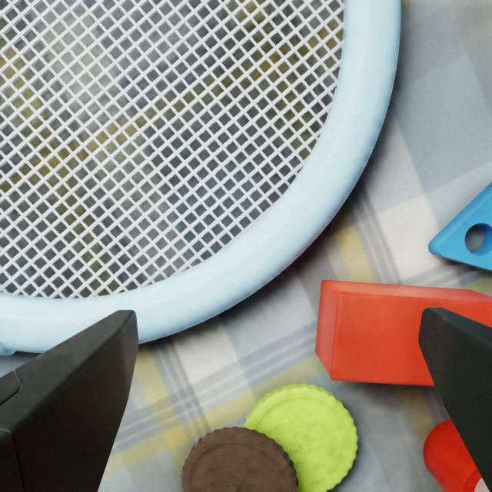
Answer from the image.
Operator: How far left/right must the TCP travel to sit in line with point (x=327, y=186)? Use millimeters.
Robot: The lateral shift required before the jaws line up with point (x=327, y=186) is 21 mm right.
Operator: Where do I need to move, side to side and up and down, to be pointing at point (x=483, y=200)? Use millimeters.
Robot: You point straight at point (x=483, y=200) after moving 80 mm right and 17 mm up.
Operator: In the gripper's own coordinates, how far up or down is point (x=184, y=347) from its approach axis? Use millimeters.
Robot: The gripper's vertical error to point (x=184, y=347), expressed in its own frame, is 39 mm down.
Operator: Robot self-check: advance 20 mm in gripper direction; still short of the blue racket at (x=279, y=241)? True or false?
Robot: true
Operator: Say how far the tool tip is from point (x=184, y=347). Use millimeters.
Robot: Measured at the fingertips, my distance to point (x=184, y=347) is 72 mm.
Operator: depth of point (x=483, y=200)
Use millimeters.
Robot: Point (x=483, y=200) sits 163 mm from the camera.
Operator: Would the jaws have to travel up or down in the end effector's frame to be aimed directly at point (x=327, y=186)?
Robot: For pointing at point (x=327, y=186), the required vertical shift in the gripper's own frame is up.
